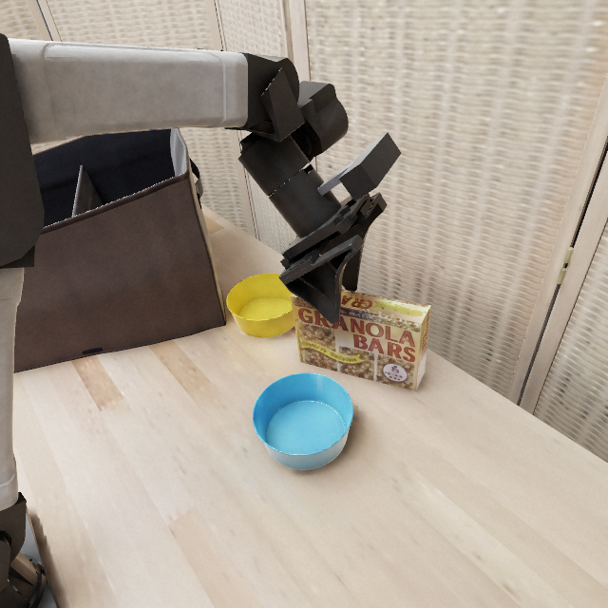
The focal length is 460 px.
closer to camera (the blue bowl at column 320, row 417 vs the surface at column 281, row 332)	The blue bowl at column 320, row 417.
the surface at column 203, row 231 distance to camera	0.631 m.
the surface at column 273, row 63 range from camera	0.391 m.
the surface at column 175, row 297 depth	0.665 m.
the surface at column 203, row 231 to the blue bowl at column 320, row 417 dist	0.292 m.
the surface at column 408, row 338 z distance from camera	0.537 m.
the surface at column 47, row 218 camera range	0.873 m.
